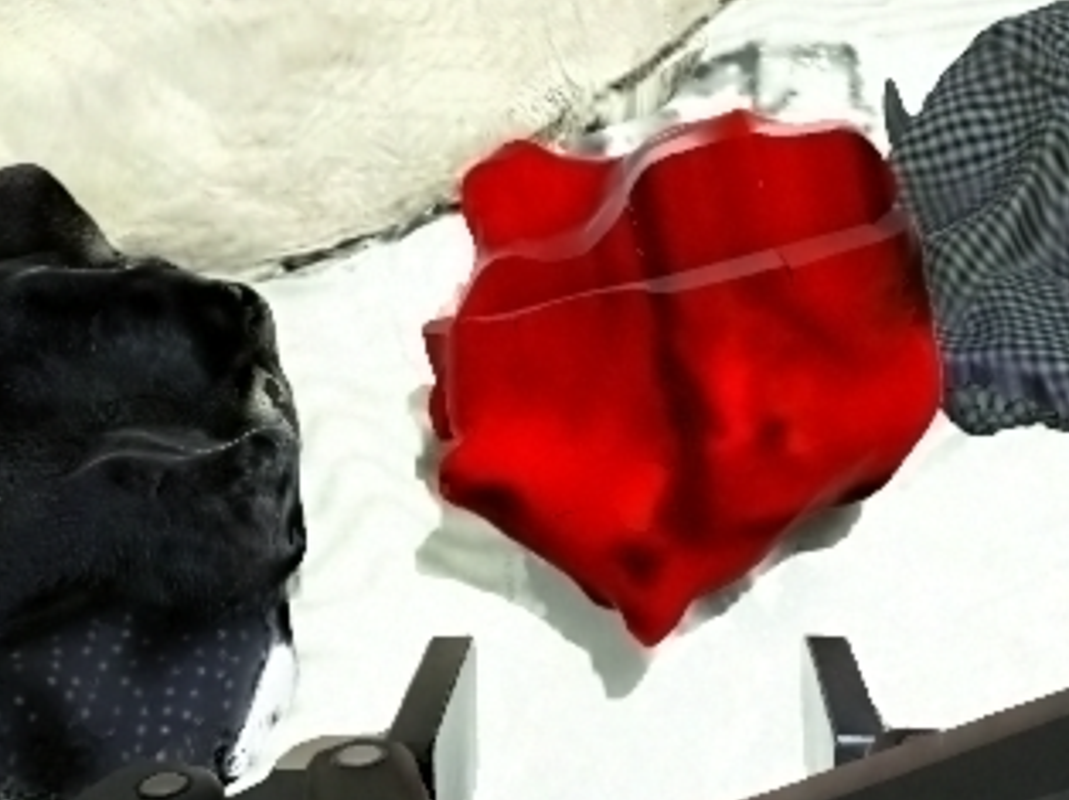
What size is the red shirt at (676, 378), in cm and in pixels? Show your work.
Real size ≈ 17.7 cm
Edge pixels: (429, 416), (935, 339)
Size in pixels = √((935 - 429)² + (416 - 339)²) = 512 px
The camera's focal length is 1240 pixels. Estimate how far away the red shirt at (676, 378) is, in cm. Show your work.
Distance from the camera = focal length · real size / size in pixels = 1240 · 17.7 / 512 = 42.9 cm
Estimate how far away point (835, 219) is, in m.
0.419
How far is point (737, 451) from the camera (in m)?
0.383
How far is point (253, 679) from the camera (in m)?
0.401
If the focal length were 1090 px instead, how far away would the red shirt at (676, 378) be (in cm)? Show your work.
Distance from the camera = focal length · real size / size in pixels = 1090 · 17.7 / 512 = 37.7 cm
